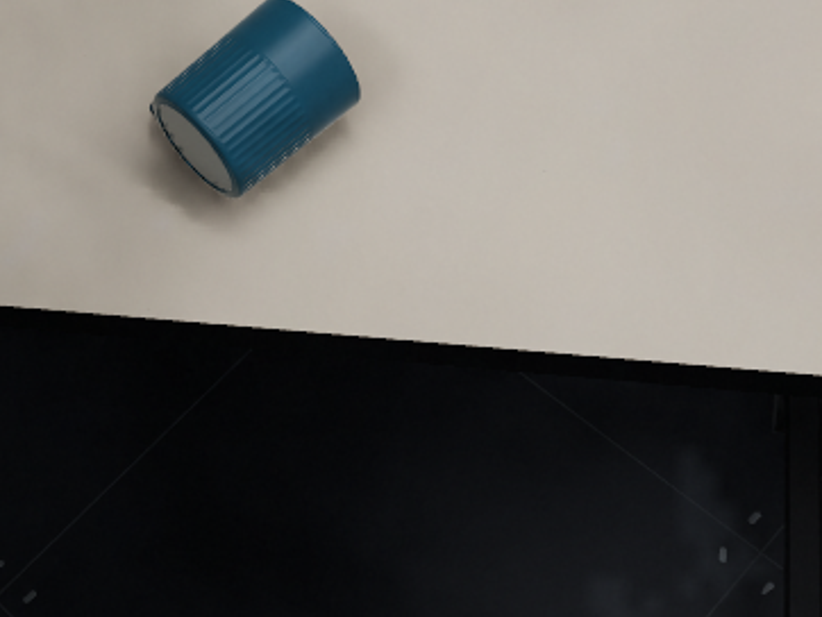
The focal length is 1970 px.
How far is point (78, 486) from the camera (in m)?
1.903
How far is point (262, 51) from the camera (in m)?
1.107
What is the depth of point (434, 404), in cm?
191.5
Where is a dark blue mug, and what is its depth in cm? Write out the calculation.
Location: (273, 55)
Edges: (180, 156), (331, 36)
Apparent size = √((331 - 180)² + (156 - 36)²) = 193 px
True size ≈ 11.6 cm
Distance from the camera = focal length × true size / apparent size = 1970 × 11.6 / 193 = 118.4 cm
